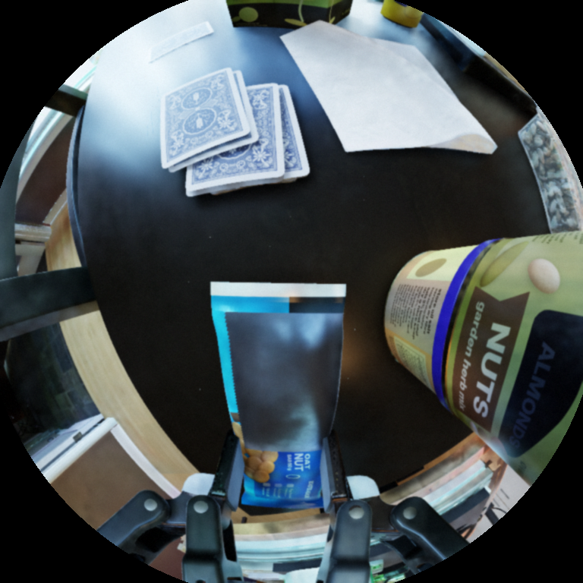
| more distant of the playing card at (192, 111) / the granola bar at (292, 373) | the playing card |
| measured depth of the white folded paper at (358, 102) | 109 millimetres |
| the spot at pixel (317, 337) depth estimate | 75 millimetres |
